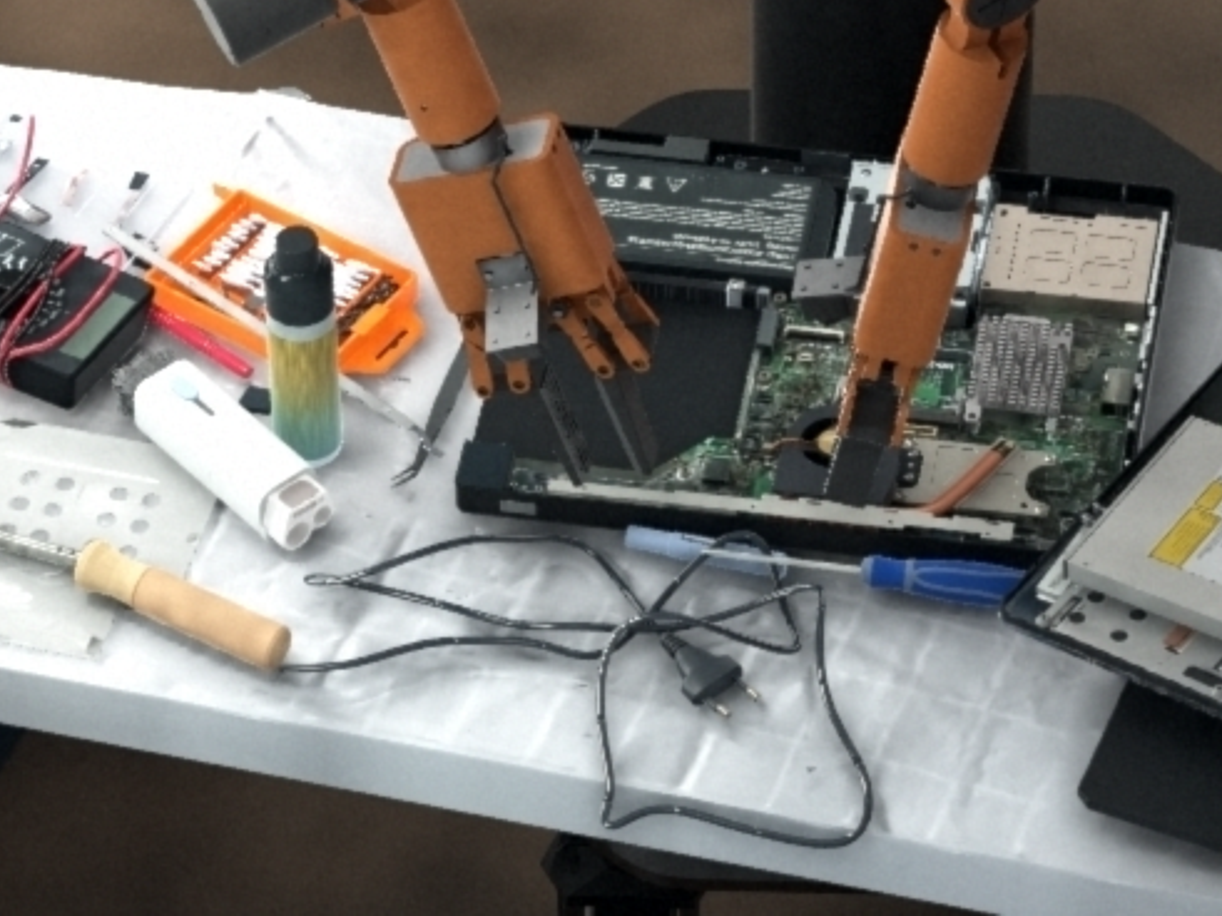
> What's the distance to the wooden-handled soldering iron at [113, 576] from the camera position?
The wooden-handled soldering iron at [113, 576] sits about 3.75 m away.
> For my lab report, what is the width of the white cleaning brush at [237, 479]?
Roughly 0.04 m.
> what depth is the white cleaning brush at [237, 479] at
Its depth is about 3.78 m.
